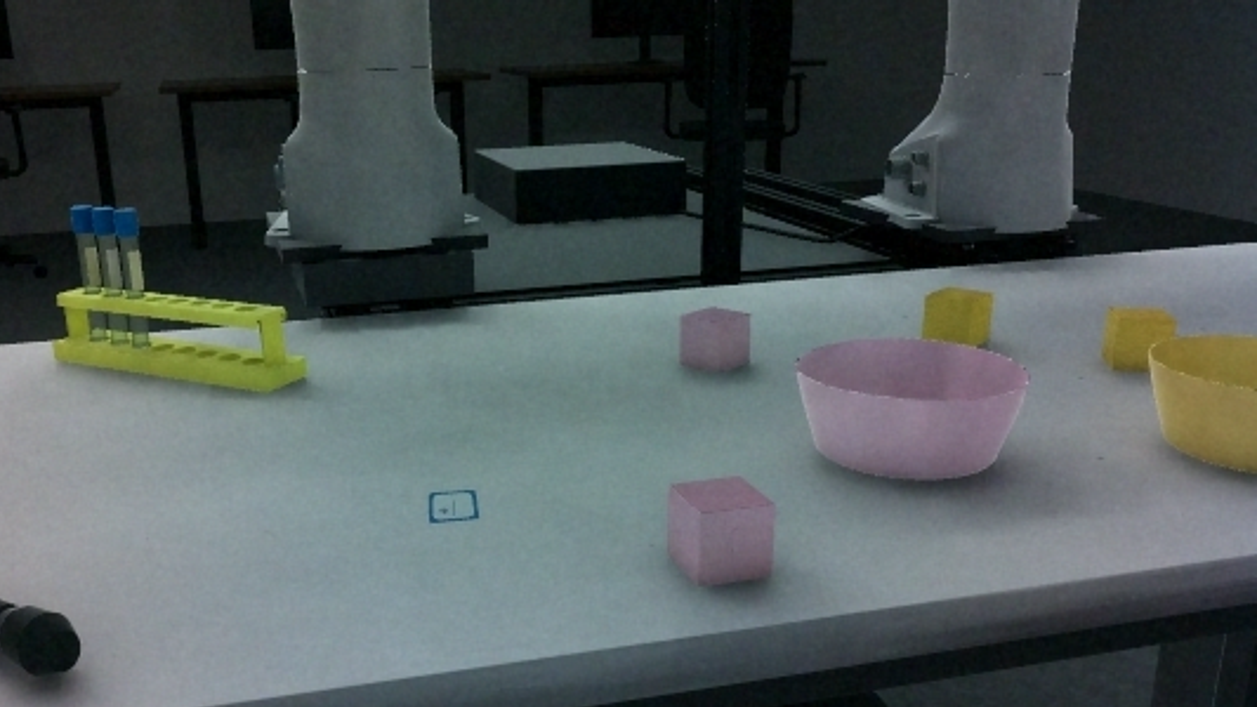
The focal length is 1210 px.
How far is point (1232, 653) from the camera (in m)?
1.35
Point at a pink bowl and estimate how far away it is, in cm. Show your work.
Position in the image: (890, 415)
Endpoints: (804, 407), (1020, 407)
Span in pixels = 1020 − 804 = 216 px
Physical span ≈ 10.6 cm
Distance from the camera = focal length × physical span ÷ span in pixels = 1210 × 10.6 ÷ 216 = 59.4 cm
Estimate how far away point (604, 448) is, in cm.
68.1
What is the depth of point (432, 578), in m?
0.53
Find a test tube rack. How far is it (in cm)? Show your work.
Position in the image: (211, 357)
Endpoints: (176, 379), (185, 297)
Span in pixels = √((185 − 176)² + (379 − 297)²) = 82 px
Physical span ≈ 5.7 cm
Distance from the camera = focal length × physical span ÷ span in pixels = 1210 × 5.7 ÷ 82 = 84.1 cm
